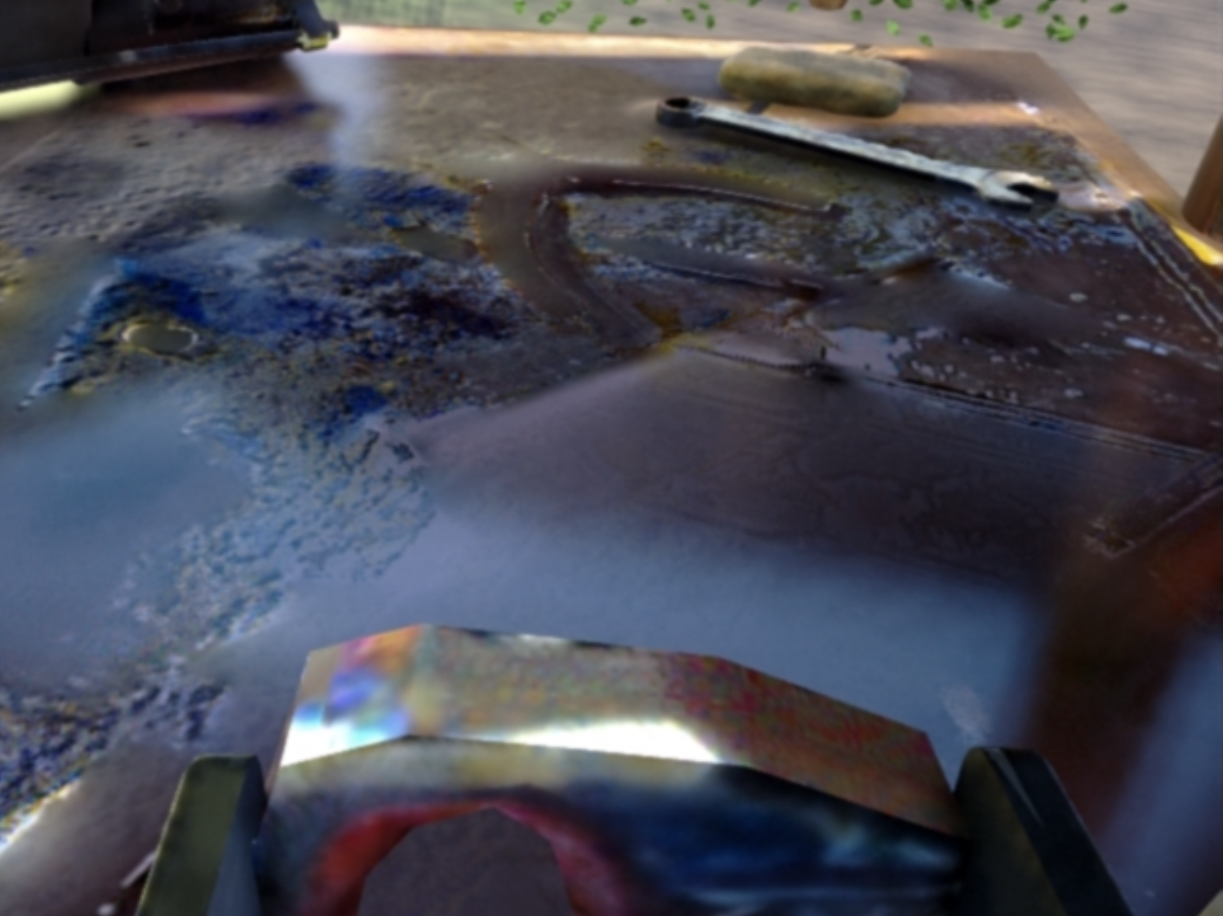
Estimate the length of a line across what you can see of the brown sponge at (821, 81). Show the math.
Physical size: about 10.6 cm
Edges: (722, 66), (906, 94)
Size in pixels = sqrt((906 - 722)^2 + (94 - 66)^2) = 186 px
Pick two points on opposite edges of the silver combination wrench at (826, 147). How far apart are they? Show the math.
Physical size: about 21.0 cm
Edges: (657, 108), (1057, 201)
Size in pixels = sqrt((1057 - 657)^2 + (201 - 108)^2) = 411 px
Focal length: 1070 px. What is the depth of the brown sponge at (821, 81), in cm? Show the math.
Depth = focal length * physical size / size in pixels = 1070 * 10.6 / 186 = 61.0 cm
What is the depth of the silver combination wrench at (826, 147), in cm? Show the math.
Depth = focal length * physical size / size in pixels = 1070 * 21.0 / 411 = 54.7 cm
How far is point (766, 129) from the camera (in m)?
0.574
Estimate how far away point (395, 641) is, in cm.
11.1
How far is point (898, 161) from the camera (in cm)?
54.5
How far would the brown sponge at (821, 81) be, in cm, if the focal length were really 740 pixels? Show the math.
Depth = focal length * physical size / size in pixels = 740 * 10.6 / 186 = 42.2 cm
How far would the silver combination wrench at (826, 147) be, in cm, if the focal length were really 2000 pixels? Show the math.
Depth = focal length * physical size / size in pixels = 2000 * 21.0 / 411 = 102.2 cm
